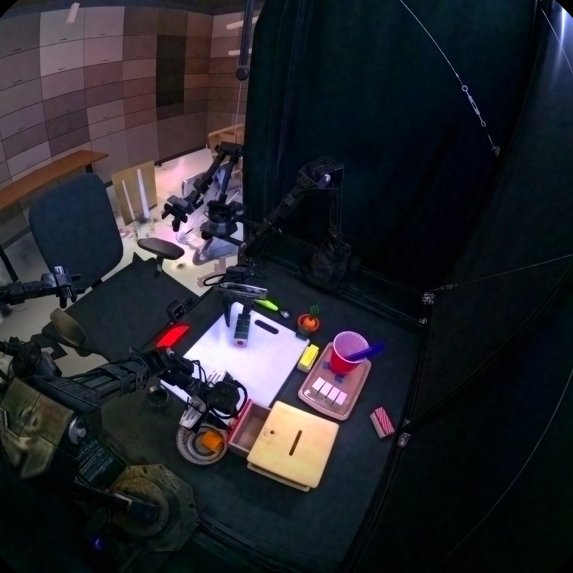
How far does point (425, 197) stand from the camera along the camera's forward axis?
0.800 meters

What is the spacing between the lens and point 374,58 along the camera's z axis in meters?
0.609

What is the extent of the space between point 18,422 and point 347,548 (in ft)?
2.125

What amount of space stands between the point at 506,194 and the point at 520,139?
0.179 meters

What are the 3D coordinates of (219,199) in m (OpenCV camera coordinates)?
(-0.281, -0.361, 1.067)

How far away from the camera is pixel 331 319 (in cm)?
88.7

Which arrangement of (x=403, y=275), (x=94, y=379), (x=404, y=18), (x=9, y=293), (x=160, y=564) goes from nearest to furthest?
1. (x=94, y=379)
2. (x=160, y=564)
3. (x=9, y=293)
4. (x=404, y=18)
5. (x=403, y=275)

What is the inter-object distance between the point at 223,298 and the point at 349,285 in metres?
0.516

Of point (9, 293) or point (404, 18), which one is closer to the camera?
point (9, 293)

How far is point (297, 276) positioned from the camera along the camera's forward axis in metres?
0.995

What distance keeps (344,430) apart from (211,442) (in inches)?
12.96

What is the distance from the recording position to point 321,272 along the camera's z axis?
37.72 inches

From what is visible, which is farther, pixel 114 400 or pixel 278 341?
pixel 278 341

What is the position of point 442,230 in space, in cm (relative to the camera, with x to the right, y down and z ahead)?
(55.1, -19.7, 83.4)

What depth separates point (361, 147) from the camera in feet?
2.782

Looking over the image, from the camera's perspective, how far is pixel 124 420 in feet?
1.790

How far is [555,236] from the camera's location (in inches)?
11.00
